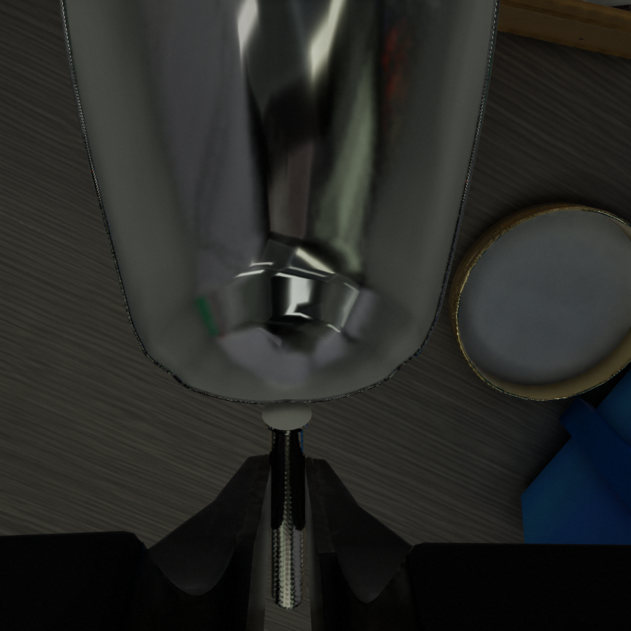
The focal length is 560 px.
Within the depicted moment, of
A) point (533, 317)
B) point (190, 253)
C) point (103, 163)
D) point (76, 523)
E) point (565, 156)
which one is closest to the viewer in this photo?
point (103, 163)

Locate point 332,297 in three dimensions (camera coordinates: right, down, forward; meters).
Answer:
(0.004, -0.004, 0.128)

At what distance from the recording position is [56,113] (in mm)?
214

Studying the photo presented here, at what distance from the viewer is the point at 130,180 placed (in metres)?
0.094

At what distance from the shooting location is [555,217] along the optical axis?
9.03 inches

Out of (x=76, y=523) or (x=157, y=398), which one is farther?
(x=76, y=523)

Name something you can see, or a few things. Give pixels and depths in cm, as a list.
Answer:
- round jar lid (561, 322): 24.5 cm

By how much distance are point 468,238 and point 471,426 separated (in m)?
0.091

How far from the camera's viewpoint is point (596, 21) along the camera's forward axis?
0.558ft

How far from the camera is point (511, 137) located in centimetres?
22.1

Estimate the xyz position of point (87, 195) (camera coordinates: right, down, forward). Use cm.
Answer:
(-9.1, -4.8, 22.5)

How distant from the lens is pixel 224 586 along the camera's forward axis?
0.230 feet

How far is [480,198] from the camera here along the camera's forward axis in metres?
0.228

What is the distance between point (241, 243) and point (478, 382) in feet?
0.559

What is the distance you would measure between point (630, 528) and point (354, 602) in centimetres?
19.4

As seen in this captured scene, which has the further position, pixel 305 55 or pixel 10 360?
pixel 10 360

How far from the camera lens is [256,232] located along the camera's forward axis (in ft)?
0.397

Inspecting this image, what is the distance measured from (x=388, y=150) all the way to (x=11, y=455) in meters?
0.247
